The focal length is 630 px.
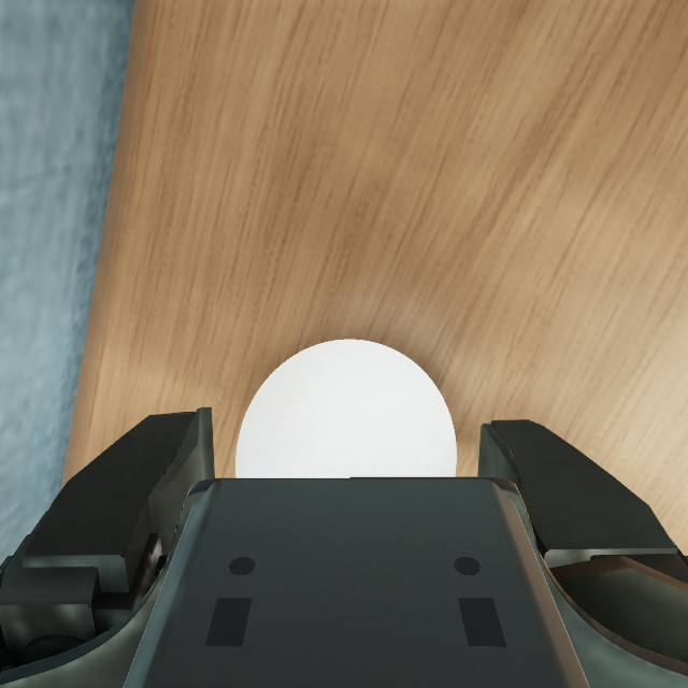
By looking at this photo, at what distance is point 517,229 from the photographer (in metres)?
0.124

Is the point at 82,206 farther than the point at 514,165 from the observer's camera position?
Yes

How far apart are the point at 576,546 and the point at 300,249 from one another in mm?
82

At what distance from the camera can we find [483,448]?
0.119 meters

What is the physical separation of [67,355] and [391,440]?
0.108 meters

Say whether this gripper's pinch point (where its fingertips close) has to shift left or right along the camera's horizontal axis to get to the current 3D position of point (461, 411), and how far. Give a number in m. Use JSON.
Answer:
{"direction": "right", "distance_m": 0.025}

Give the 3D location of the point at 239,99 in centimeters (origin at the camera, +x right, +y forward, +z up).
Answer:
(-2.1, 12.8, 4.9)

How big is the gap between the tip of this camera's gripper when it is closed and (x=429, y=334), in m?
0.031

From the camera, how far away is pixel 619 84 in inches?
4.40

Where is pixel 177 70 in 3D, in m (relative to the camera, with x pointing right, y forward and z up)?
(-0.034, 0.129, 0.056)

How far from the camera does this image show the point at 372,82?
0.121 m

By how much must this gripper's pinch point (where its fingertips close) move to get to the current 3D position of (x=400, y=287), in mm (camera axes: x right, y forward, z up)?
(11, 6, 35)

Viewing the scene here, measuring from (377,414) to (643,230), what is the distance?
62 millimetres

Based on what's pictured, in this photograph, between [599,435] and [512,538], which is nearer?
[512,538]

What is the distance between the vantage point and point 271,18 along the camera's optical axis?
121mm

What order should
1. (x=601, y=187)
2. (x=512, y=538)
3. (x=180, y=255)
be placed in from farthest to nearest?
(x=180, y=255) → (x=601, y=187) → (x=512, y=538)

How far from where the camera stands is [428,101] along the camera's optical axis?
12.0 cm

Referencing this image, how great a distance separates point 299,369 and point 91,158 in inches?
3.09

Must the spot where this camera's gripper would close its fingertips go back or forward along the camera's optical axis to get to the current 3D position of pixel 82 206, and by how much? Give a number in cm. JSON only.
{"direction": "forward", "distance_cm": 2.5}

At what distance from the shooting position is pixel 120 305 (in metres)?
0.151

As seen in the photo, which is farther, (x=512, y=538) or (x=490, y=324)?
(x=490, y=324)

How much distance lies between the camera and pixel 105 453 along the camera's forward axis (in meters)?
0.102

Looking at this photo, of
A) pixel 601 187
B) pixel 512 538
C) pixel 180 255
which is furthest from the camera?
pixel 180 255

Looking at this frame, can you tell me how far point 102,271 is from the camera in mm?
151

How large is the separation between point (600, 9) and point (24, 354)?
143mm

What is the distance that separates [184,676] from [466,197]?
0.346ft

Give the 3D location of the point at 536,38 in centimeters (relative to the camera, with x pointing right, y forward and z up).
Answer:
(3.4, 11.2, 5.4)
